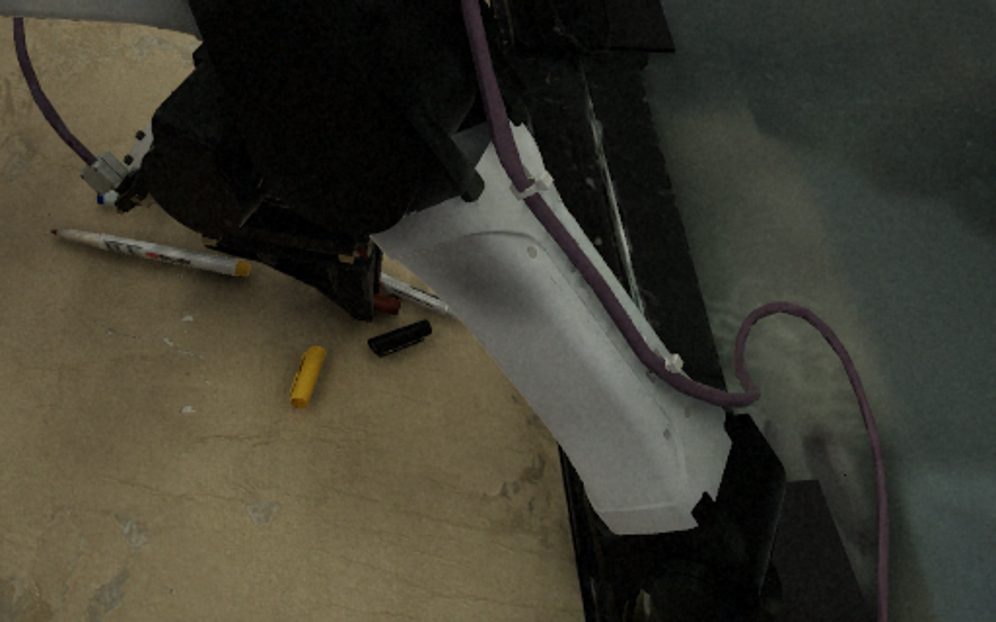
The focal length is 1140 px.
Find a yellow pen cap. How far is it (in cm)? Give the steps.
Pixel: (312, 358)
Opposite edges: (295, 406), (317, 346)
Size in the image = sqrt((317 - 295)**2 + (406 - 346)**2) = 64 px
True size ~ 4.1 cm
Distance = focal length * true size / size in the image = 1140 * 4.1 / 64 = 73.0 cm
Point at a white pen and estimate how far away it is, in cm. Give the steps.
Pixel: (125, 245)
Opposite edges: (52, 230), (248, 270)
Size in the image = sqrt((248 - 52)**2 + (270 - 230)**2) = 200 px
True size ~ 13.3 cm
Distance = focal length * true size / size in the image = 1140 * 13.3 / 200 = 75.8 cm
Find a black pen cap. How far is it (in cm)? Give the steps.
Pixel: (374, 343)
Opposite edges: (371, 349), (431, 327)
Size in the image = sqrt((431 - 371)**2 + (349 - 327)**2) = 64 px
True size ~ 4.2 cm
Distance = focal length * true size / size in the image = 1140 * 4.2 / 64 = 74.8 cm
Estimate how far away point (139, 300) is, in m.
0.740
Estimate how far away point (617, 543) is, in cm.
53.1
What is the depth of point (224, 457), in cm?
67.4
